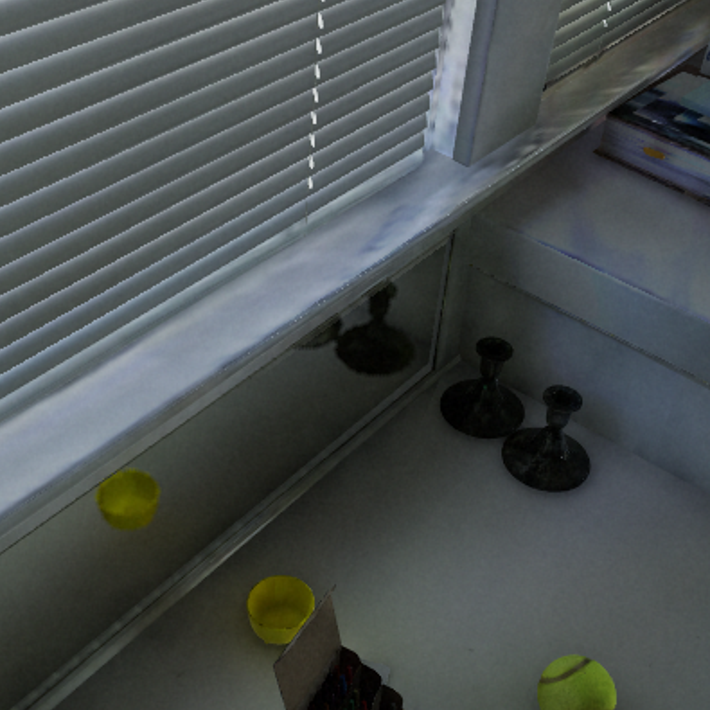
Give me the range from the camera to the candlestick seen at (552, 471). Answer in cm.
105.8
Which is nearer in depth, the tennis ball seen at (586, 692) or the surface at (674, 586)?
tennis ball seen at (586, 692)
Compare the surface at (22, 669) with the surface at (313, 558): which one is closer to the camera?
surface at (22, 669)
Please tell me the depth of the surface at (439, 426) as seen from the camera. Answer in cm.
111.5
